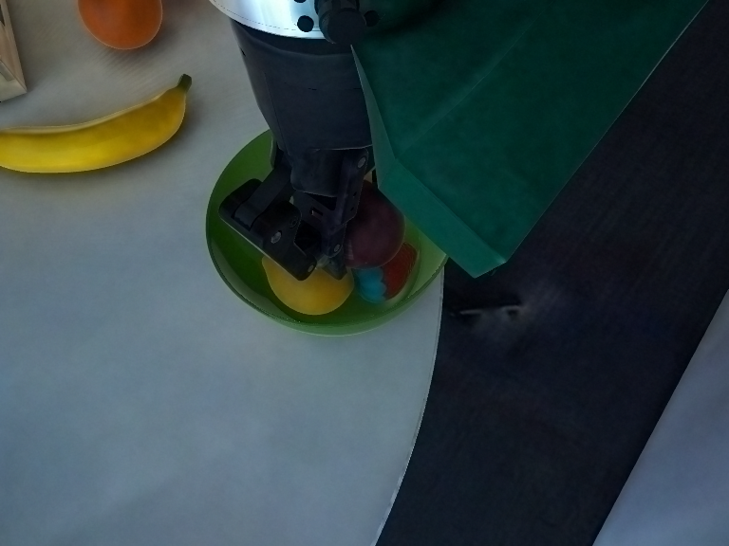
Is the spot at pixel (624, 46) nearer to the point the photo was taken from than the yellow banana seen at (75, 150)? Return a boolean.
True
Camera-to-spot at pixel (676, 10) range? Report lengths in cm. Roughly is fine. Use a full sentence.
The z-distance from the camera to the spot at pixel (676, 10) is 16 centimeters.
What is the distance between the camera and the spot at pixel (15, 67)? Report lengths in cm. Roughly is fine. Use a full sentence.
Relative to the camera, the spot at pixel (15, 67) sits at a depth of 51 centimeters.
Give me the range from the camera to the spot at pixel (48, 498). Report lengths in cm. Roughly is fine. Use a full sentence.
The picture puts the spot at pixel (48, 498) at a depth of 35 centimeters.
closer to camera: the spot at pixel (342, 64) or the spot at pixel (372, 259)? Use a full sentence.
Of the spot at pixel (342, 64) and the spot at pixel (372, 259), nearest the camera position is the spot at pixel (342, 64).
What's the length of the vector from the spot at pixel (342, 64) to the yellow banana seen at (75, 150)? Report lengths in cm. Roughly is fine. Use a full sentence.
The straight-line distance between the spot at pixel (342, 64) and the yellow banana seen at (75, 150) is 35 centimeters.
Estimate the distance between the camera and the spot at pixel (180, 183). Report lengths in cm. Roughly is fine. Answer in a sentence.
The distance from the camera to the spot at pixel (180, 183) comes out to 45 centimeters.
